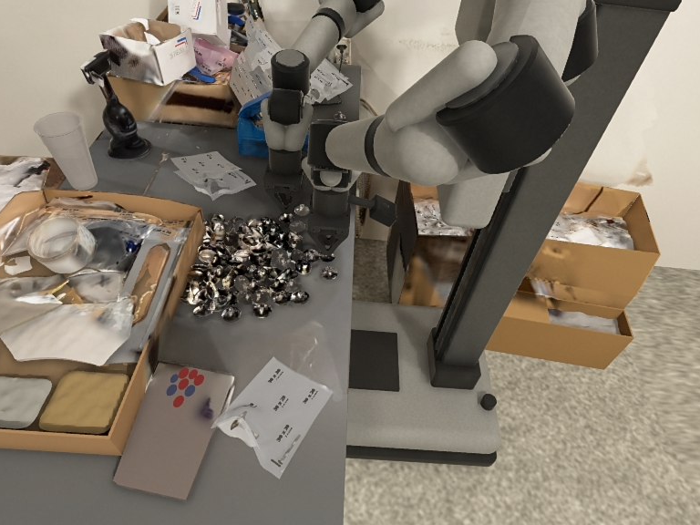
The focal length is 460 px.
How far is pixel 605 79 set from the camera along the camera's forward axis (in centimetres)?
67.8

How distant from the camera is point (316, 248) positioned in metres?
0.863

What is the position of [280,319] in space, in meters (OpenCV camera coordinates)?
(-0.113, 0.093, 0.746)

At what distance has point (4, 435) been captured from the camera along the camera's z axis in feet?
1.778

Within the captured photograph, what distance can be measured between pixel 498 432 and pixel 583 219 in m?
0.916

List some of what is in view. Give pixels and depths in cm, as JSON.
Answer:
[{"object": "tall plastic tumbler", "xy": [67, 139], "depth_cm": 82.9}, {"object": "flat box", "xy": [182, 418], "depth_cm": 61.2}, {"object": "brown cardboard box", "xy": [13, 439], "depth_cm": 55.3}, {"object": "white carton", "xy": [159, 46], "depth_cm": 95.8}, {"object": "white bag", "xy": [266, 409], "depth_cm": 62.7}]

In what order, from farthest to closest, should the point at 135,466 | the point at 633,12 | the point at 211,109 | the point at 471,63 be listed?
the point at 211,109
the point at 633,12
the point at 135,466
the point at 471,63

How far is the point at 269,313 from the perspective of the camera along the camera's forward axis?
0.743 meters

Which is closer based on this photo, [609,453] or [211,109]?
[211,109]

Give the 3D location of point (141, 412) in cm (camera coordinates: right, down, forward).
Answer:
(-27.7, 20.0, 61.3)

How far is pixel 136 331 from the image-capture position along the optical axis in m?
0.664

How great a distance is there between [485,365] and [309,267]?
0.815 m

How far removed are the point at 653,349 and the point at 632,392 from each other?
0.811 ft

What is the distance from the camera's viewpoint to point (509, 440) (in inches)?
56.19

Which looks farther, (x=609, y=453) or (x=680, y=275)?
(x=680, y=275)

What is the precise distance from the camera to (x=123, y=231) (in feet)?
2.531

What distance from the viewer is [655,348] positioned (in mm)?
1720

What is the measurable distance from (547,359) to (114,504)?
1.478 metres
